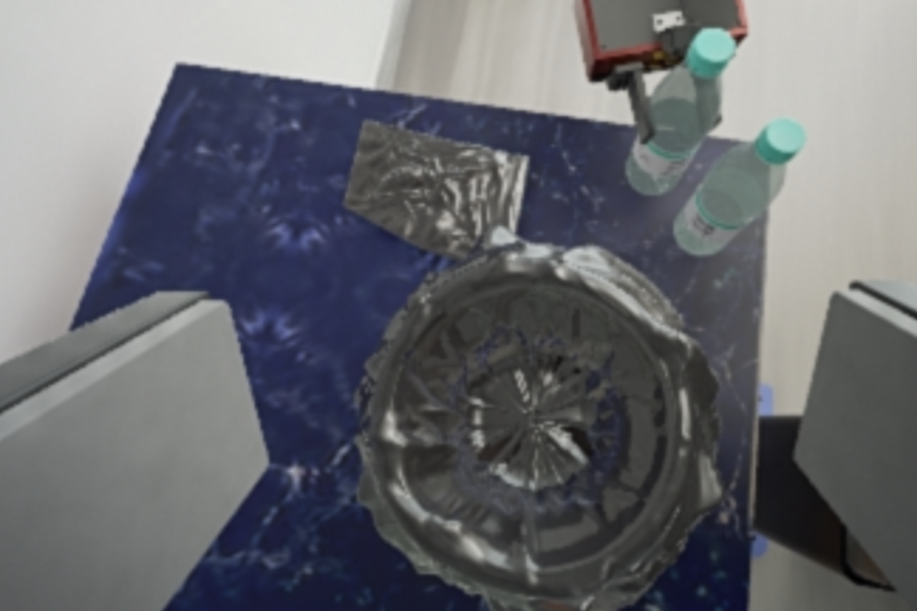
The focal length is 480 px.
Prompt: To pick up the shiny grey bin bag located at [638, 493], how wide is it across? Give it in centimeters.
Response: Just about 22.3 cm.

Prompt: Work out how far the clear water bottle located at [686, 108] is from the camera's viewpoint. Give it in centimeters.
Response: 41.3 cm.

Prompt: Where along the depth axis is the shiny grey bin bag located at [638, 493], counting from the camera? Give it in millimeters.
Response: Maybe 292 mm.

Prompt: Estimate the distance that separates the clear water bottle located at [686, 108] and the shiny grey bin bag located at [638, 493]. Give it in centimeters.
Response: roughly 31.8 cm

